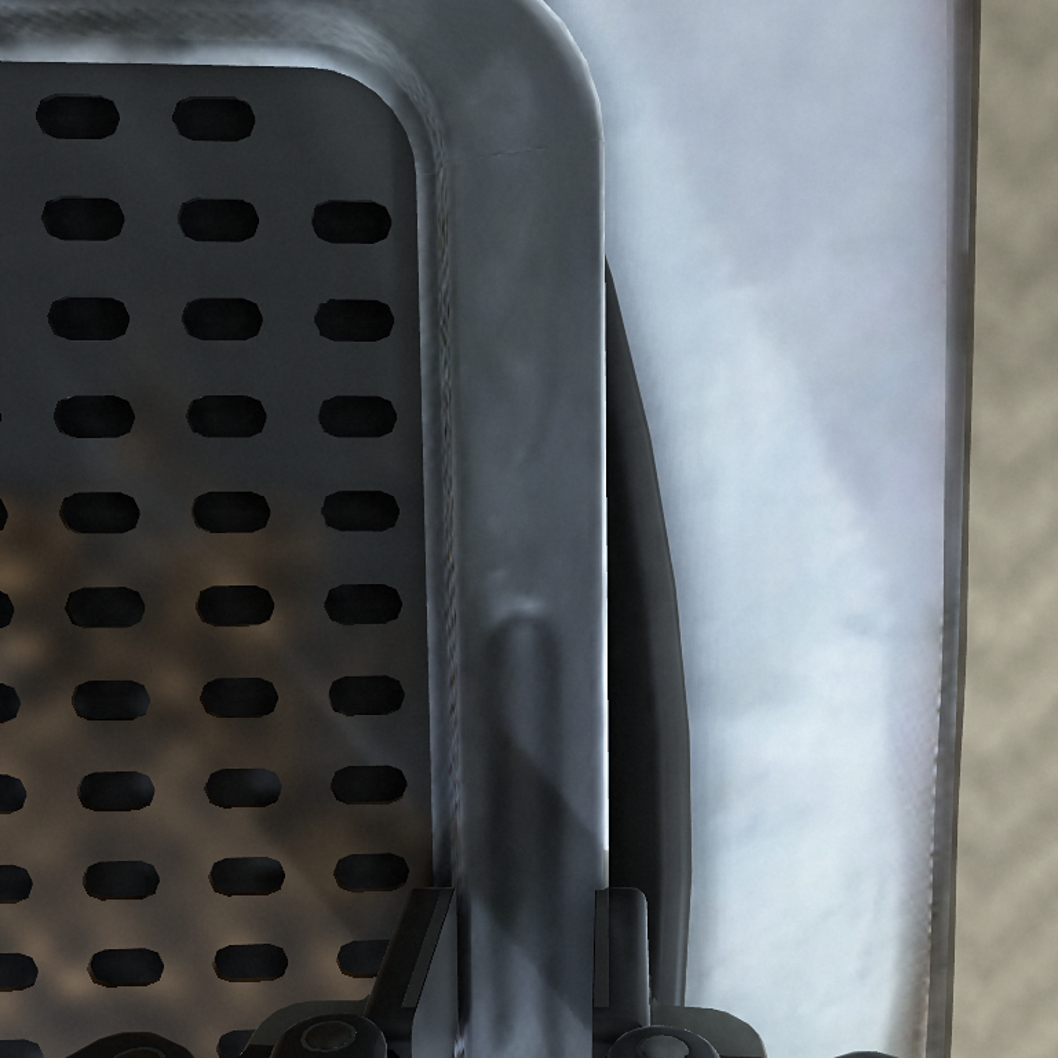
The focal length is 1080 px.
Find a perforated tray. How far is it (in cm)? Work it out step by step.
Location: (482, 551)
Endpoints: (4, 528), (605, 528)
Span in the image = 605 - 4 = 601 px
Physical span ≈ 8.4 cm
Depth = focal length · physical span / span in the image = 1080 · 8.4 / 601 = 15.1 cm
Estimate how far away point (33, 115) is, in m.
0.15
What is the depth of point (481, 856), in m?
0.15
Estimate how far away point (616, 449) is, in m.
0.16
